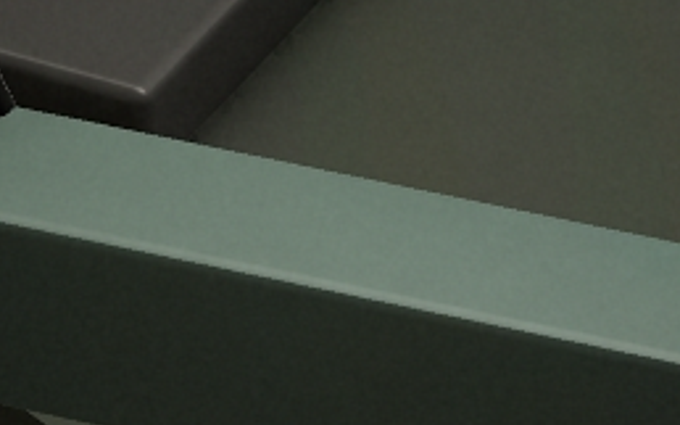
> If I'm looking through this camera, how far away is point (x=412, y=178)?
About 953 mm.
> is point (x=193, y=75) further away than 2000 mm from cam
No.
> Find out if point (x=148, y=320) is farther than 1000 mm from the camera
No.
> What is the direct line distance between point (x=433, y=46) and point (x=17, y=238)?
About 255 mm.
